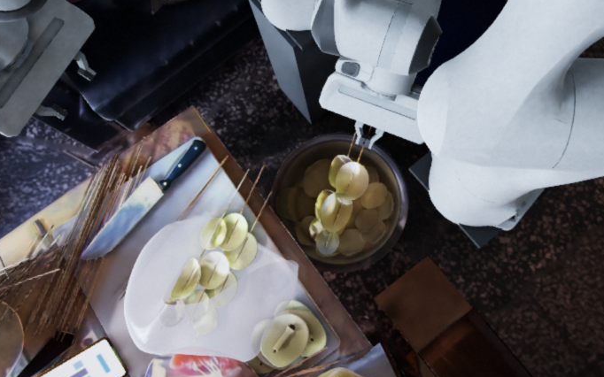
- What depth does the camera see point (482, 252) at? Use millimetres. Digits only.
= 1214
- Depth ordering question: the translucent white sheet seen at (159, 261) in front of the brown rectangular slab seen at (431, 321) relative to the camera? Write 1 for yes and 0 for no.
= 1
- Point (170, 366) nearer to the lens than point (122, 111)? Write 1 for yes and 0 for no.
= 1
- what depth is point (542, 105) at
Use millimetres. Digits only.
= 428
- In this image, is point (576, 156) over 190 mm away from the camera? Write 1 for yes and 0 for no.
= 1
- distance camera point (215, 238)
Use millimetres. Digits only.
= 827
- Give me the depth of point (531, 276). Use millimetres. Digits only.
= 1192
